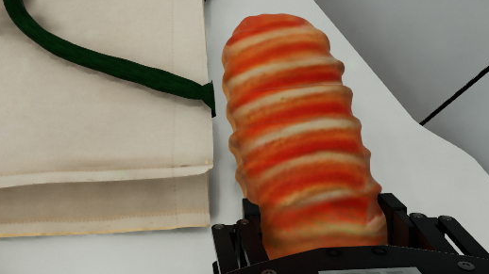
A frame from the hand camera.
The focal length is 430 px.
[request] how far should the hand go to the side and up or down to be in front of the cream handbag at 19,16
Give it in millimetres.
[reply] Left: 191 mm / up: 93 mm.
[request] Would a 60 mm advance of the TCP along its approach vector fall short of the cream handbag at 19,16?
[reply] Yes.
